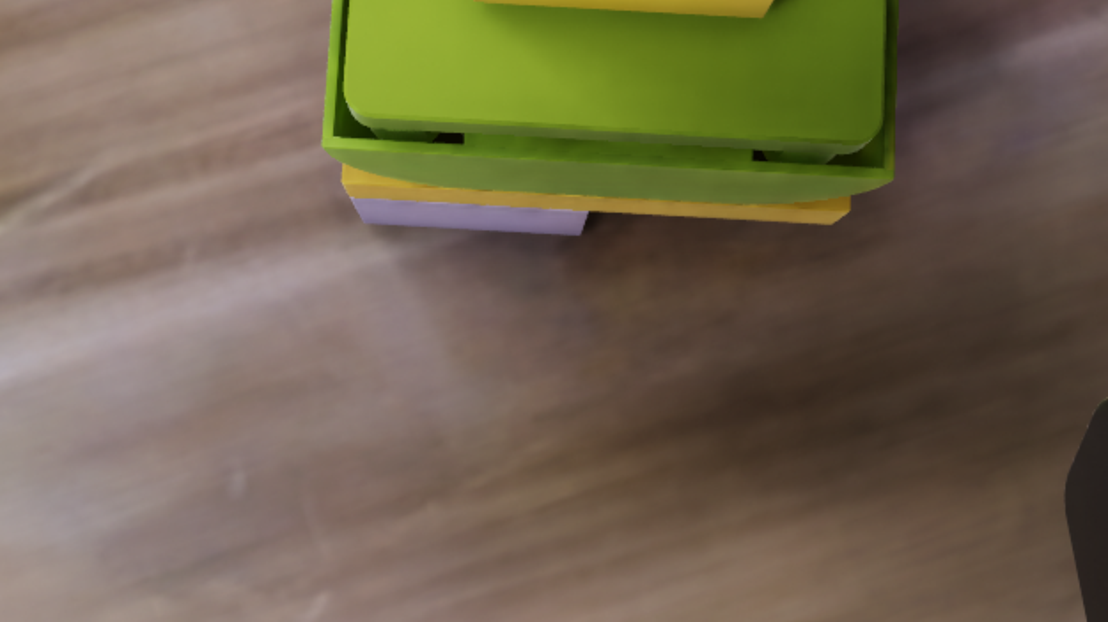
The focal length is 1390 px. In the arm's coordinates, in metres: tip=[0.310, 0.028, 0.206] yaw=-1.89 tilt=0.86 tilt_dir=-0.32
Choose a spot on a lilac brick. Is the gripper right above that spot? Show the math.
Lilac brick: at (367, 206)
Where the gripper would land: (465, 459)
Offset right in the picture ≈ -0.014 m
Offset up in the picture ≈ 0.035 m
Picture right, in the arm's axes = (cos(yaw), sin(yaw)) = (cos(-1.89), sin(-1.89)) = (-0.314, -0.949)
Picture up, in the arm's axes = (-sin(yaw), cos(yaw)) = (0.949, -0.314)
Move = offset right * picture right + offset up * picture up = -0.014 * (-0.314, -0.949) + 0.035 * (0.949, -0.314) = (0.038, 0.002) m
Goal = tip + move = (0.310, 0.028) + (0.038, 0.002) = (0.348, 0.030) m
Length of the move = sqrt(0.038^2 + 0.002^2) = 0.038 m
Lined up (within 0.02 m)? 0.038 >= 0.02, so no
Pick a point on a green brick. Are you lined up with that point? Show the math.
Green brick: at (412, 11)
Where the gripper would land: (465, 459)
Offset right in the picture ≈ -0.004 m
Offset up in the picture ≈ 0.048 m
Picture right, in the arm's axes = (cos(yaw), sin(yaw)) = (cos(-1.89), sin(-1.89)) = (-0.314, -0.949)
Picture up, in the arm's axes = (-sin(yaw), cos(yaw)) = (0.949, -0.314)
Move = offset right * picture right + offset up * picture up = -0.004 * (-0.314, -0.949) + 0.048 * (0.949, -0.314) = (0.047, -0.011) m
Goal = tip + move = (0.310, 0.028) + (0.047, -0.011) = (0.357, 0.017) m
Length of the move = sqrt(0.047^2 + (-0.011)^2) = 0.048 m
Lined up (within 0.02 m)? 0.048 >= 0.02, so no
